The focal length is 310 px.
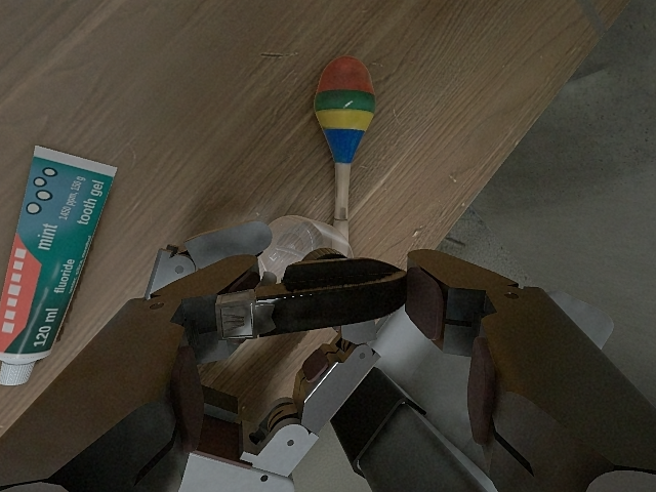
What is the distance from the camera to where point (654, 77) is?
625 mm

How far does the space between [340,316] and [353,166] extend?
0.25 metres

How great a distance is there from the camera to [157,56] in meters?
0.28

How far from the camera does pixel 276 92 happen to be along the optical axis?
1.038ft

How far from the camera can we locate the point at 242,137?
0.31 meters

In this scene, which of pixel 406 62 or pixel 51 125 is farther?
pixel 406 62

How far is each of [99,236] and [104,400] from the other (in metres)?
0.26

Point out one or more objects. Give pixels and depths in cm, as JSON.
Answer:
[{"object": "colourful maraca", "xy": [346, 97], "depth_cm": 27.9}, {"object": "black spray nozzle", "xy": [305, 292], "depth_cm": 12.4}]

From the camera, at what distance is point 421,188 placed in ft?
1.24

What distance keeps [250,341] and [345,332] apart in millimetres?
142

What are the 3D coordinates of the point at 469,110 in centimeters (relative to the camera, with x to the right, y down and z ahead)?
(17.6, -16.8, 38.6)

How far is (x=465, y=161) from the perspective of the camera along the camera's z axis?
0.39m

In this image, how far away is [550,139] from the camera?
898 mm

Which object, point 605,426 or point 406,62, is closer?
point 605,426

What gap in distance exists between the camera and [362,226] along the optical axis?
1.177 ft

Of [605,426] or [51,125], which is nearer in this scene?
[605,426]

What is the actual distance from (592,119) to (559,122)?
78 mm

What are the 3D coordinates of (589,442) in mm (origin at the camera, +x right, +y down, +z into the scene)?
(52, 39, 62)
